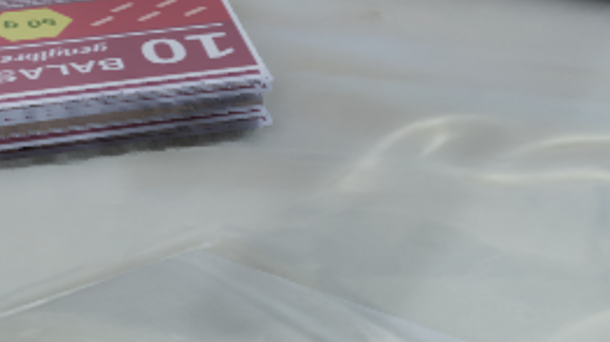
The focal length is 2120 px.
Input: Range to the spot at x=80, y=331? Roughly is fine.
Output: It's 16 inches away.
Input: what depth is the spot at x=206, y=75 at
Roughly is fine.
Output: Close to 19 inches.
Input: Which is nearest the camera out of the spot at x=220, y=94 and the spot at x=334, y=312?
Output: The spot at x=334, y=312 sits closer.
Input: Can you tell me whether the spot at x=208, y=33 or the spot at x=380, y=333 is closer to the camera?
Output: The spot at x=380, y=333 is nearer the lens.
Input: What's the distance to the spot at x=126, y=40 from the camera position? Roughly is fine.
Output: The spot at x=126, y=40 sits about 20 inches away.
